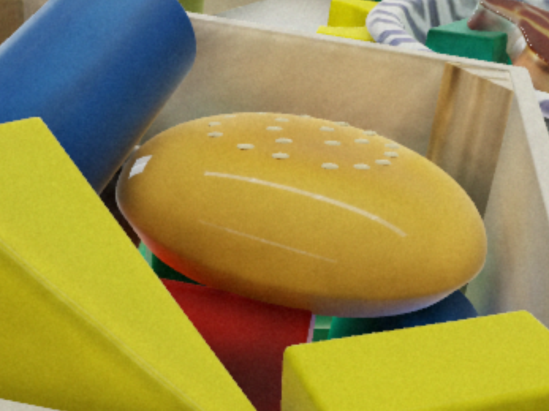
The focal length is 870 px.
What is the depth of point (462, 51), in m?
0.304
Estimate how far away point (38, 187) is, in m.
0.099
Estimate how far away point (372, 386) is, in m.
0.082
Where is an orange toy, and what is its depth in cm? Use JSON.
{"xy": [250, 222], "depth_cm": 13.1}
